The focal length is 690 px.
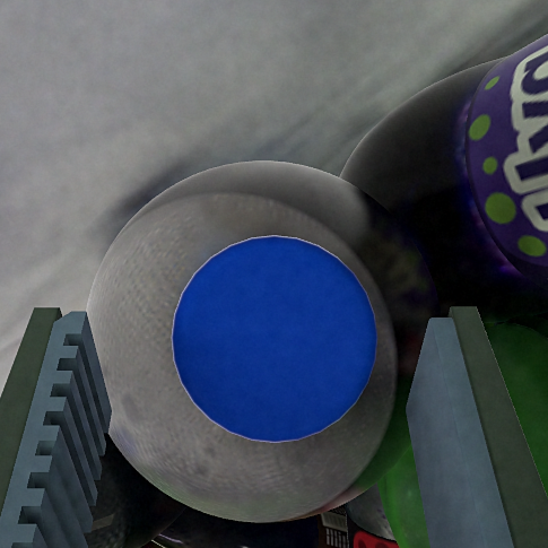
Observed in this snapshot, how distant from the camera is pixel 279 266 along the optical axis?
9.8cm

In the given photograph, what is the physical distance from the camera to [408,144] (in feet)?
0.809

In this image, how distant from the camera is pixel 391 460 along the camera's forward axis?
0.159 meters

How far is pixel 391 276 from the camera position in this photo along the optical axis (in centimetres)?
14.2

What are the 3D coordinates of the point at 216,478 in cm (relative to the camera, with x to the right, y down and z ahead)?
(-1.2, 4.1, 14.0)

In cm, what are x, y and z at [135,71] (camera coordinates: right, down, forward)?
(-2.1, -3.1, 10.4)

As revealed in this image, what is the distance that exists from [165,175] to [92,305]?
3.6cm

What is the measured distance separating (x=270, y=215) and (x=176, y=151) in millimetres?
31

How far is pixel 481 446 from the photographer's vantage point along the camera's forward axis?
81 millimetres

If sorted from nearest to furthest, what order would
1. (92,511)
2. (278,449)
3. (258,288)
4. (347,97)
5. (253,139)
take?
(258,288)
(278,449)
(253,139)
(347,97)
(92,511)

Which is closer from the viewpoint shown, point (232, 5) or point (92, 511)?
point (232, 5)

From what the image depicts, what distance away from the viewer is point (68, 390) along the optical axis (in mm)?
86

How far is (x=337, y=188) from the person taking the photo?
160 millimetres

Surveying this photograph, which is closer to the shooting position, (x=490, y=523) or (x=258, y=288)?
(x=490, y=523)

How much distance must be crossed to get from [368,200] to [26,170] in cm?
8.3

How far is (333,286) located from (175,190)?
7.7cm

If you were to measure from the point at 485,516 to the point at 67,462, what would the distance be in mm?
49

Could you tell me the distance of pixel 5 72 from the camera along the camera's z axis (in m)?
0.083

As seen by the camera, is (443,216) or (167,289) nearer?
(167,289)

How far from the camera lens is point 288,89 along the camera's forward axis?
161 millimetres

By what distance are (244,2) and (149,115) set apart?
0.095 feet

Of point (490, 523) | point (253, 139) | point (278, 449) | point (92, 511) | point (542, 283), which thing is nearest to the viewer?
point (490, 523)

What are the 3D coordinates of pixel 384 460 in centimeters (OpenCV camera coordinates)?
(2.4, 4.1, 15.4)
